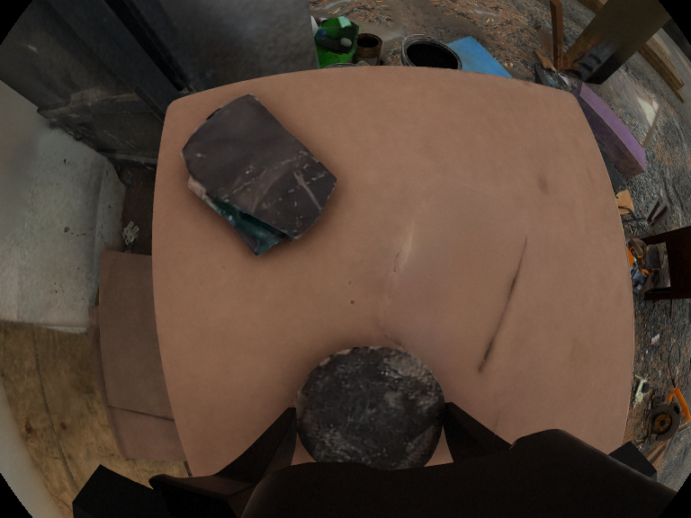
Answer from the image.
the green container near (335, 36) depth = 595mm.
spatial distance the dark grey slab near (266, 158) to point (630, 153) = 1349mm.
point (597, 81) to point (246, 459) depth separation = 727mm.
the dark grey slab near (266, 158) camera range = 151mm.
point (140, 119) range from camera = 384mm.
point (439, 415) distance from viewpoint = 121mm.
estimated 3D distance, point (246, 459) to the green container near (335, 36) = 855mm.
